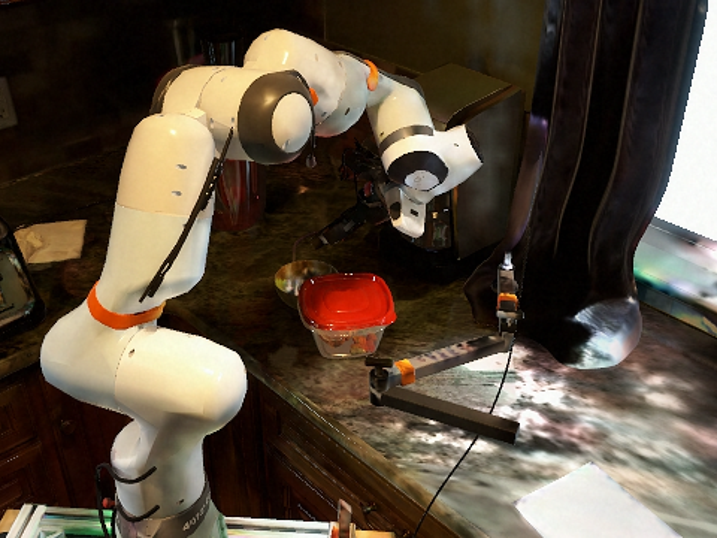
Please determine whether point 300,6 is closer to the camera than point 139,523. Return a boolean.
False
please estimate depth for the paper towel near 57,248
Approximately 1.74 m.
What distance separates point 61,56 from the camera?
Somewhere near 1.96 m.
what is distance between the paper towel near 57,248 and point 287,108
Estimated: 0.96 m.
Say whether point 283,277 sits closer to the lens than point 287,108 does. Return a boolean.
False
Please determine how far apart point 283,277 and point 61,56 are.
Straight line: 0.83 m.
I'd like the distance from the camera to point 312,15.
Close to 1.98 m.
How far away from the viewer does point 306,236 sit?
Close to 1.78 m.
